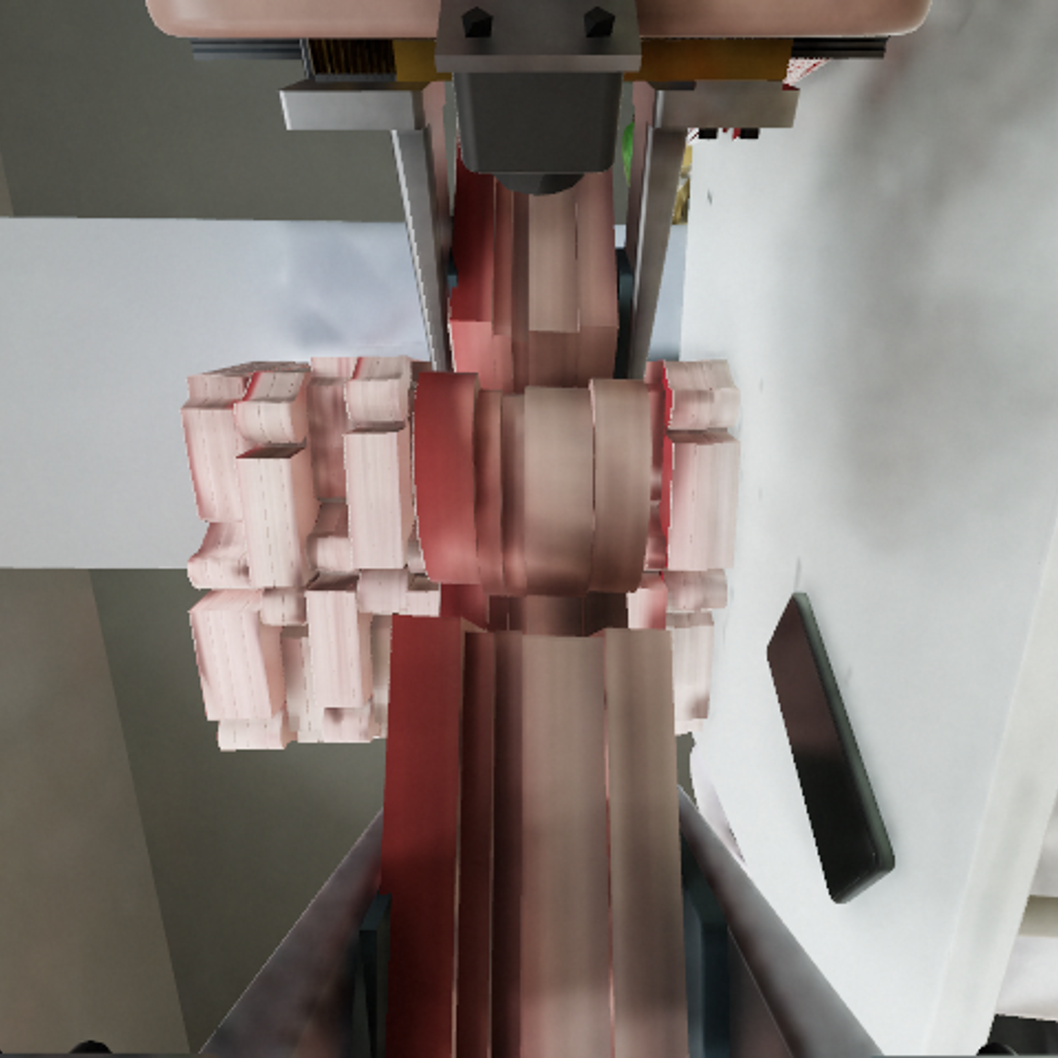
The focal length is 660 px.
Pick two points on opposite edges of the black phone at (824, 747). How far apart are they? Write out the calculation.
Actual span ≈ 16.1 cm
Edges: (784, 606), (865, 890)
Apparent span = √((865 - 784)² + (890 - 606)²) = 295 px
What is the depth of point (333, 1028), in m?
0.068
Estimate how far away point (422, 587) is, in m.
0.584
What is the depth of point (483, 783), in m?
0.089
